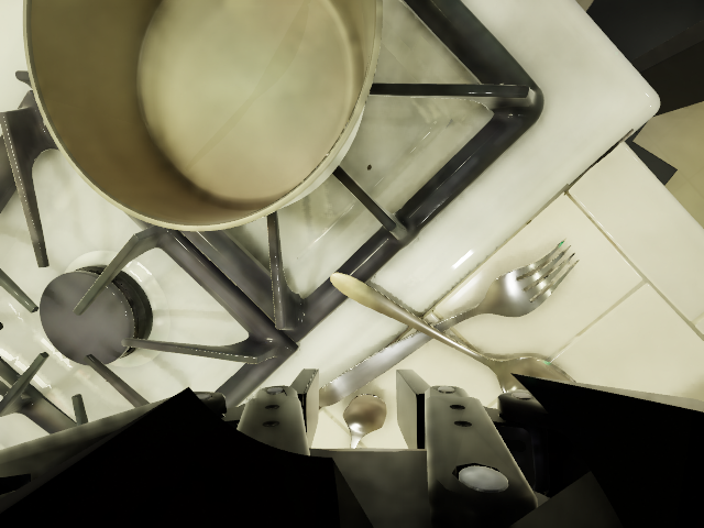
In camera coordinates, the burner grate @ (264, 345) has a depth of 25 cm.
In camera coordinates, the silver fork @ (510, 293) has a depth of 21 cm.
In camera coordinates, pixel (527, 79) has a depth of 20 cm.
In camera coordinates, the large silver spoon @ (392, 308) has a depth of 23 cm.
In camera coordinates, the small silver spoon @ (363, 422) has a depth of 25 cm.
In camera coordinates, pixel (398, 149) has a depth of 25 cm.
